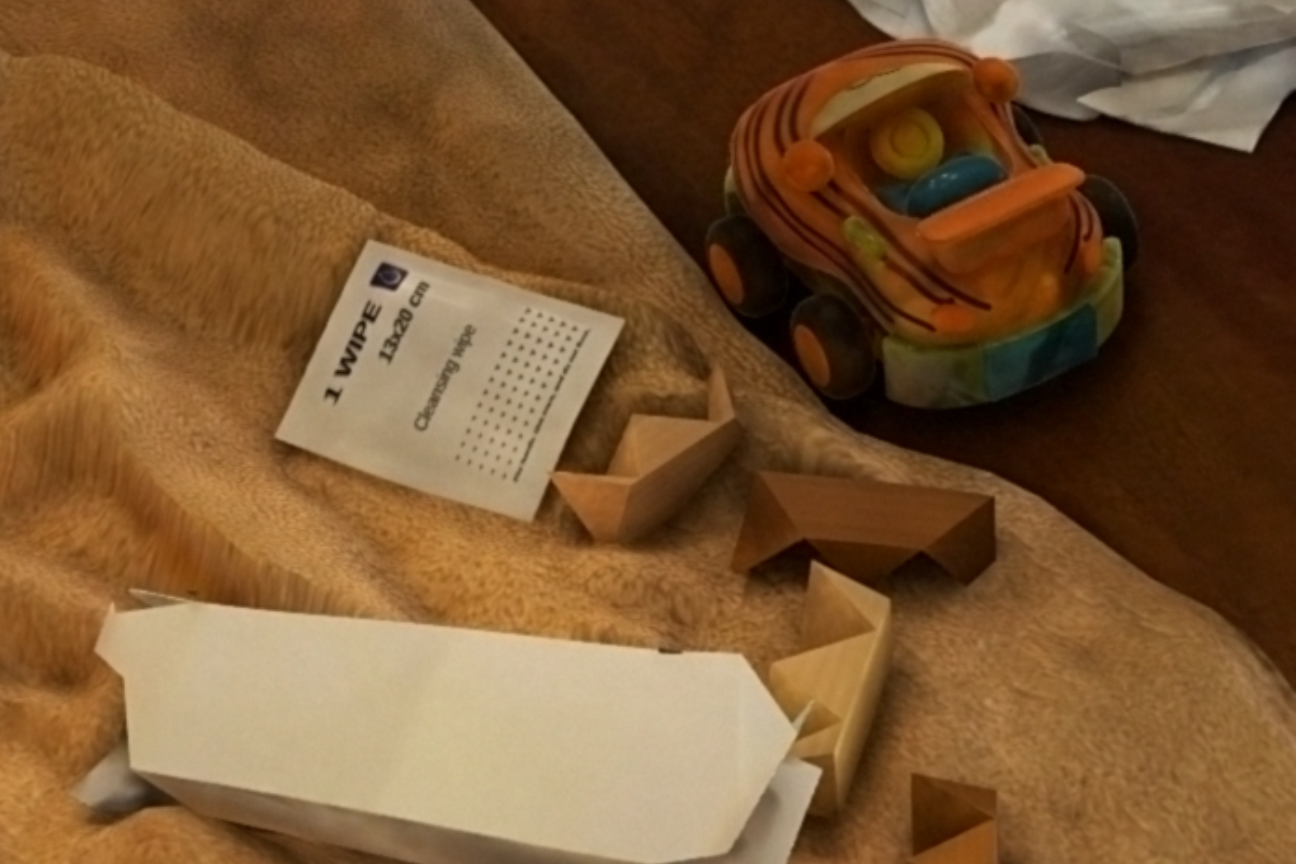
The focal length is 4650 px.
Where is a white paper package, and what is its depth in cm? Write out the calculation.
Location: (666, 729)
Edges: (119, 673), (806, 807)
Apparent size = sqrt((806 - 119)^2 + (807 - 673)^2) = 700 px
True size: about 17.6 cm
Distance from the camera = focal length * true size / apparent size = 4650 * 17.6 / 700 = 116.9 cm
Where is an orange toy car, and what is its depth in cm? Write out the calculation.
Location: (969, 212)
Edges: (784, 83), (1040, 382)
Apparent size = sqrt((1040 - 784)^2 + (382 - 83)^2) = 394 px
True size: about 11.3 cm
Distance from the camera = focal length * true size / apparent size = 4650 * 11.3 / 394 = 133.4 cm
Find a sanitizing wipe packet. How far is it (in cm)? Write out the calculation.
Location: (430, 398)
Edges: (413, 488), (484, 275)
Apparent size = sqrt((484 - 413)^2 + (488 - 275)^2) = 225 px
True size: about 6.4 cm
Distance from the camera = focal length * true size / apparent size = 4650 * 6.4 / 225 = 132.3 cm
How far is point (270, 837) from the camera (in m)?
1.16
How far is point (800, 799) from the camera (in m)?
1.10
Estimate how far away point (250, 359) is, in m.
1.30
